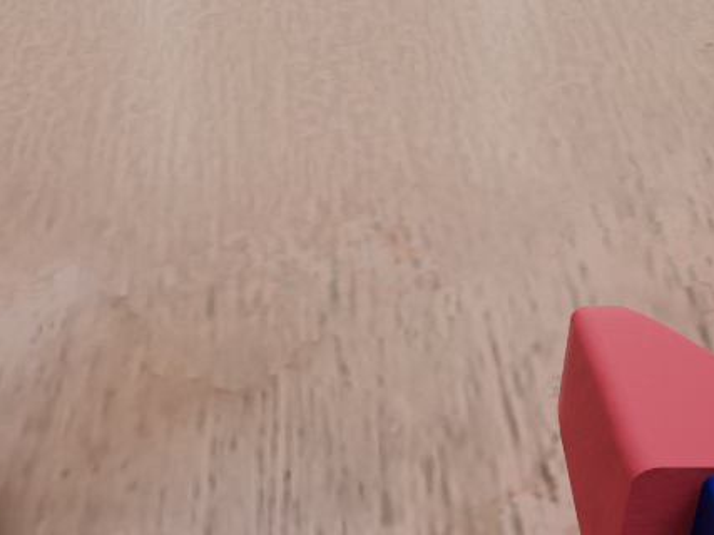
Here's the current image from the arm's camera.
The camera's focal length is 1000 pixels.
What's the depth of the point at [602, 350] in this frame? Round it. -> 0.07 m
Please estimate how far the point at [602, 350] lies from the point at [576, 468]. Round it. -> 0.01 m
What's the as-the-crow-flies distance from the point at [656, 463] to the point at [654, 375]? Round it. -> 0.01 m
